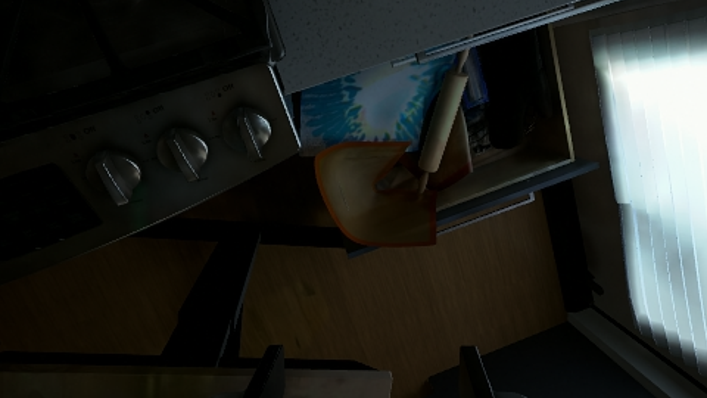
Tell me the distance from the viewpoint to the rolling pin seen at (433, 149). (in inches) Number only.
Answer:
47.2
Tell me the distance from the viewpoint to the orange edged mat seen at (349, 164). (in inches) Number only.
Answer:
46.0
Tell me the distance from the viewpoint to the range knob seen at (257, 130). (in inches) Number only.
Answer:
19.7
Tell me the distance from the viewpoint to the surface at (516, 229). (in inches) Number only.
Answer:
62.7
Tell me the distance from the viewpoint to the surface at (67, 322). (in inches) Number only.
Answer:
58.2
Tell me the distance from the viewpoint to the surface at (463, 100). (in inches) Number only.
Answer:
47.4
